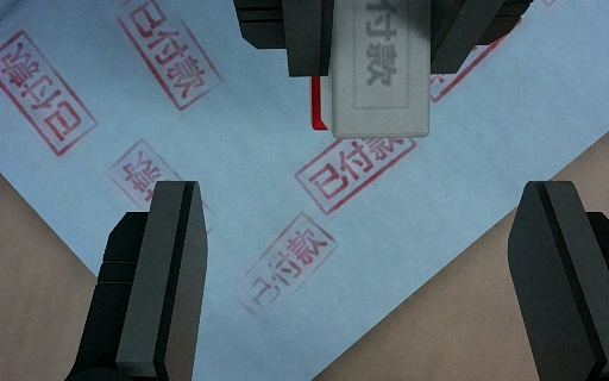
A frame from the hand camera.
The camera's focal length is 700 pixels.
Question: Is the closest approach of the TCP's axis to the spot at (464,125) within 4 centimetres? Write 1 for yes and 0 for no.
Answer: 0

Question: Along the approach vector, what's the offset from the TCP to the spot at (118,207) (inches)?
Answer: 2.7 inches

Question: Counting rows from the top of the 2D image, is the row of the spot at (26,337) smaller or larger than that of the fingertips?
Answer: larger

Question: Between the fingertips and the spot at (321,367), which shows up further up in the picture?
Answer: the fingertips

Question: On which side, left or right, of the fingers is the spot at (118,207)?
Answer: left

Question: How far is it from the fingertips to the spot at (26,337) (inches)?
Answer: 6.1 inches

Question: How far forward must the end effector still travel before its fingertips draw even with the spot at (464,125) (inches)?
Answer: 3.3 inches

